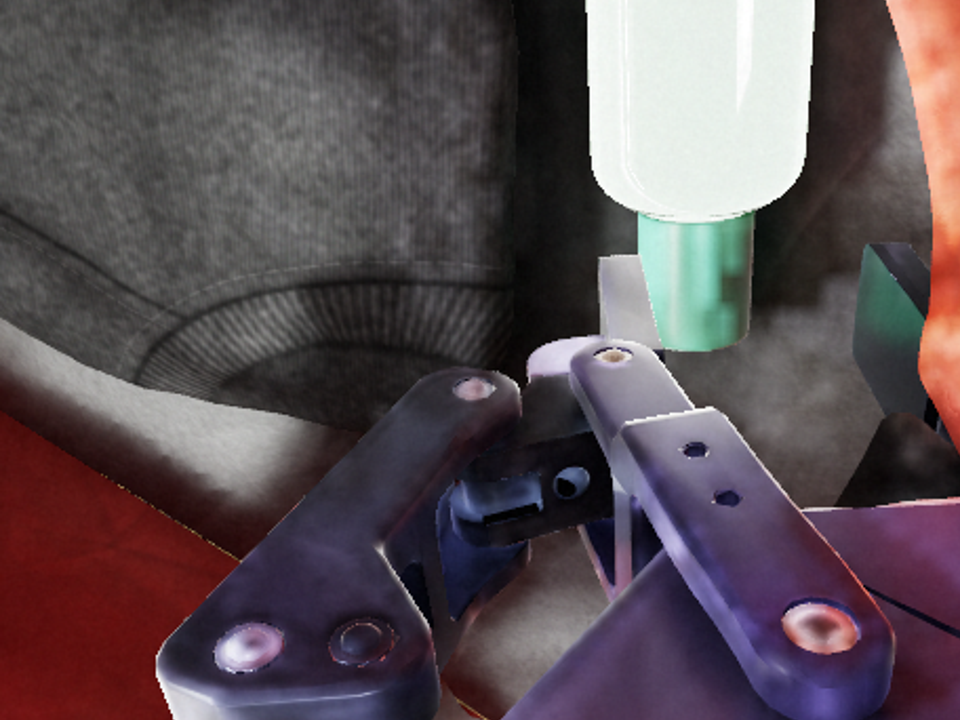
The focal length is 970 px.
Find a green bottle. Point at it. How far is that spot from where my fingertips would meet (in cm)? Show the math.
Where the fingertips would meet: pixel (744, 301), depth ~ 17.0 cm
Green bottle: pixel (681, 30), depth ~ 16.3 cm
Ahead = object depth - fingertip depth = 16.3 - 17.0 = -0.7 cm
Right of the fingertips ~ -1.2 cm
Down from the fingertips ~ -4.4 cm
Straight-line distance = sqrt(ahead**2 + right**2 + down**2) = sqrt((-0.7)**2 + (-1.2)**2 + (-4.4)**2) = 4.6 cm
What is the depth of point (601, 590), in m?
0.247
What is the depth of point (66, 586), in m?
0.248
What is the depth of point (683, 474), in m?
0.095
